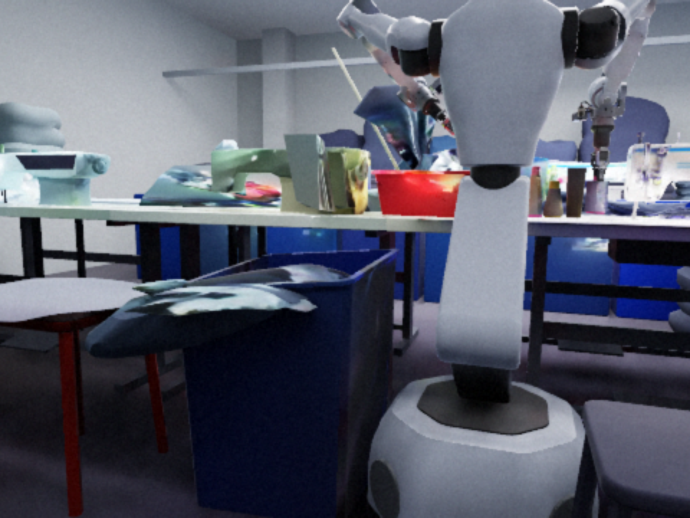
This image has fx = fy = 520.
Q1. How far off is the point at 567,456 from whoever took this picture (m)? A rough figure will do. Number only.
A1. 1.1

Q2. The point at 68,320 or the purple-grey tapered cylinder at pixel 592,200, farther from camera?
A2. purple-grey tapered cylinder at pixel 592,200

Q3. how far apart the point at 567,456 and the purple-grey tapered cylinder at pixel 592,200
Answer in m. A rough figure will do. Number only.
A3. 0.9

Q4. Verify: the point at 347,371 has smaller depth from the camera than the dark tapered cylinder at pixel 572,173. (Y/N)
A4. Y

